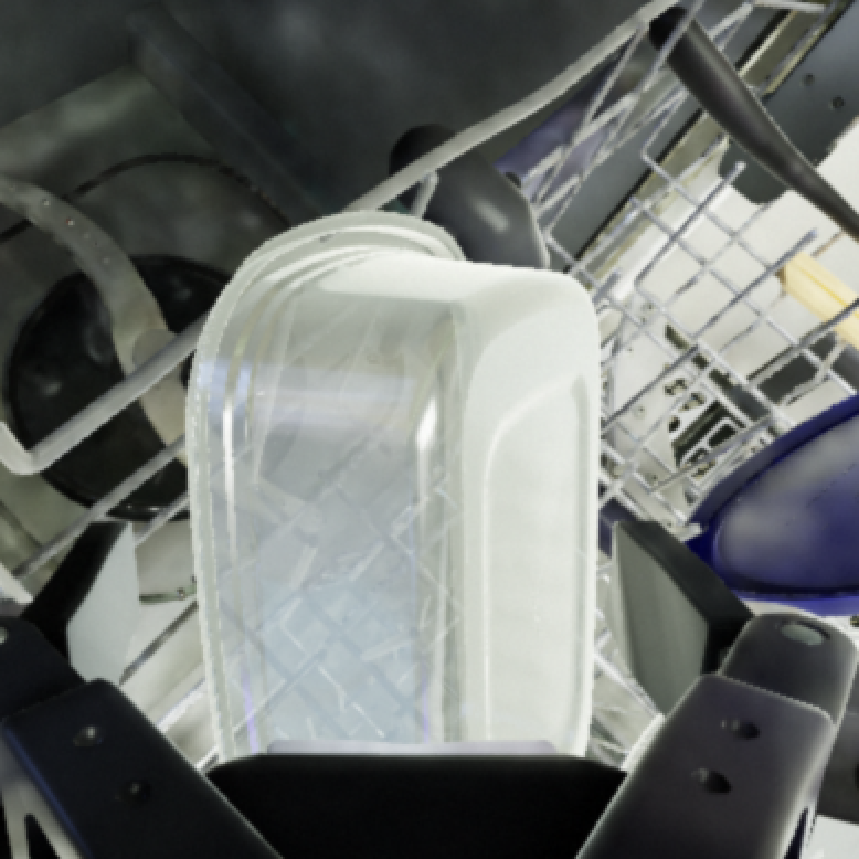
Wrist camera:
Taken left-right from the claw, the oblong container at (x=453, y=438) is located 0.016m to the right.
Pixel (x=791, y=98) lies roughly 0.400m from the fingertips.
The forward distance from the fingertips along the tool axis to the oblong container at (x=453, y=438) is 0.005m.
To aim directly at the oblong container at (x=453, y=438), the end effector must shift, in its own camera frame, up.
